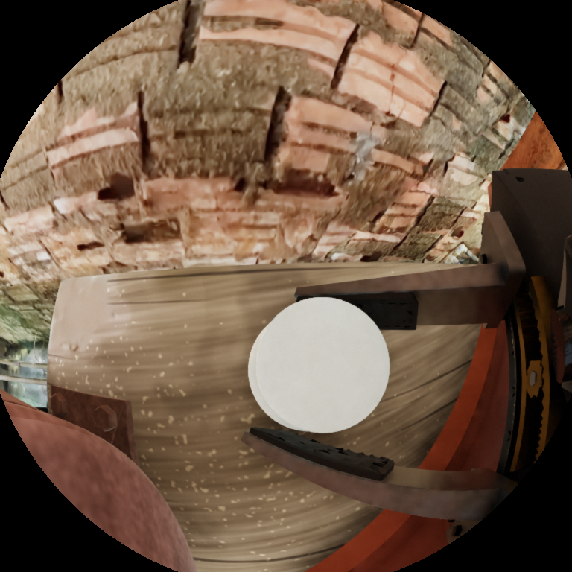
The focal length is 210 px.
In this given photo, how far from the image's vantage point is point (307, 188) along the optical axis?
15.13 inches

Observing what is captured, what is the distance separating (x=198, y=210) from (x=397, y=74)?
0.430 m

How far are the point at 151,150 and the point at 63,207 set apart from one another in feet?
0.741

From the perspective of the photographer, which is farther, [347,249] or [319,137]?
[347,249]

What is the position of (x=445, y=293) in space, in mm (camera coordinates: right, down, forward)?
(48, 2, 51)

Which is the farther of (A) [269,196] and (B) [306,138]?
(A) [269,196]

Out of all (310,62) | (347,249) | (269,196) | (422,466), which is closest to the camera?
(422,466)

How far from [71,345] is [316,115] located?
1.259 ft

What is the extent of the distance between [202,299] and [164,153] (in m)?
0.286

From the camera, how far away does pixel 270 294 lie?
0.381 feet

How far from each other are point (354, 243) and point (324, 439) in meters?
0.554

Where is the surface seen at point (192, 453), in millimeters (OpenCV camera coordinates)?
(-44, 80, 71)

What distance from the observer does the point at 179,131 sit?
0.219 metres

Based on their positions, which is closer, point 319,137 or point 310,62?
point 310,62

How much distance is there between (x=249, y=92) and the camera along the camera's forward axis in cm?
19.6

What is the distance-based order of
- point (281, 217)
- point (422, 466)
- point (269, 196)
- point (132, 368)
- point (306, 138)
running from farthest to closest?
1. point (281, 217)
2. point (269, 196)
3. point (306, 138)
4. point (132, 368)
5. point (422, 466)

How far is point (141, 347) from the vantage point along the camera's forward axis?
9.1 centimetres

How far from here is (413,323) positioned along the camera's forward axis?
6.6 cm

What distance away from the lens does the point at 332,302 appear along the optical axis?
5.8 cm

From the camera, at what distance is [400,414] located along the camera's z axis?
0.092 m

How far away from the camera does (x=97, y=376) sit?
76 millimetres

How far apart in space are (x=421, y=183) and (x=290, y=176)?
337mm

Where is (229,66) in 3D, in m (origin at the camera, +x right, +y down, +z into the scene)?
(-0.072, -0.275, 0.154)
